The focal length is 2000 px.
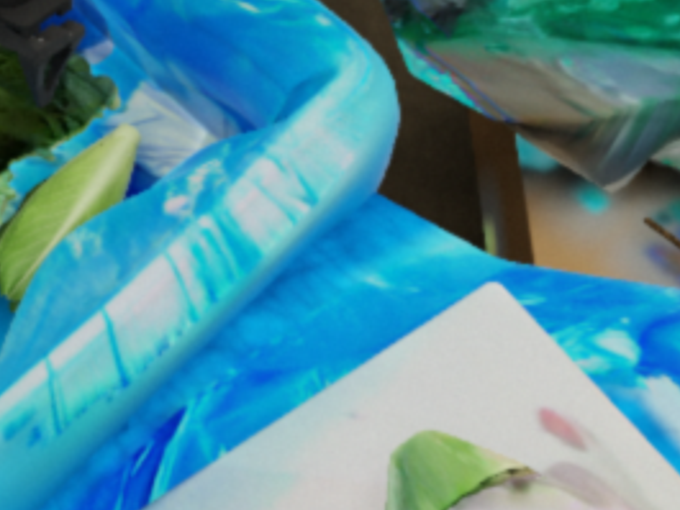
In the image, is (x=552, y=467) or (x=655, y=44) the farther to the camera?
(x=655, y=44)

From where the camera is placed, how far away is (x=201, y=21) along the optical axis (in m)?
1.89

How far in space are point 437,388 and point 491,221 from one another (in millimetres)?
904

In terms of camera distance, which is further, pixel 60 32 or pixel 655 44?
pixel 655 44

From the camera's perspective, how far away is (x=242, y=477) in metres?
1.62

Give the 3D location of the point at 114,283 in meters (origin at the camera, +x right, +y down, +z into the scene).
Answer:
(-0.190, 0.024, 1.703)

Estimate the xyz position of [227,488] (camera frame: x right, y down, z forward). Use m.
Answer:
(-0.090, 0.187, 1.614)

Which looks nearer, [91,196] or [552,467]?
[552,467]

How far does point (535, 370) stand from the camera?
170.7 cm

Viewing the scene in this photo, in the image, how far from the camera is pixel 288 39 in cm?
184.4

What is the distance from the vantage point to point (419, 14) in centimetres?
214.8

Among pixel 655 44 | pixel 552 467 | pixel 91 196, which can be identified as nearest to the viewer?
pixel 552 467

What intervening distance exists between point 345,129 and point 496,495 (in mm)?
379

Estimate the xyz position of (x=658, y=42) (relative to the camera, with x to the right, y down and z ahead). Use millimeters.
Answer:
(349, -234, 2178)

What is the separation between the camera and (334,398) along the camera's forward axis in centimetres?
167.0

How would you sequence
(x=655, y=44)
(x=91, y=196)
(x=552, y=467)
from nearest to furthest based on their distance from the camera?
1. (x=552, y=467)
2. (x=91, y=196)
3. (x=655, y=44)

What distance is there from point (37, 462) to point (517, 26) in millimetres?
787

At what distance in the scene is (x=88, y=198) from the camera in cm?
186.6

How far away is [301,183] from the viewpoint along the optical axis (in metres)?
1.79

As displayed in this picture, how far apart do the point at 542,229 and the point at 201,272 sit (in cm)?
72.8

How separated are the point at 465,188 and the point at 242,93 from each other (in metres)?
0.80

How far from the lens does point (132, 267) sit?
5.611 feet

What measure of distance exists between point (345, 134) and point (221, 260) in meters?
0.17
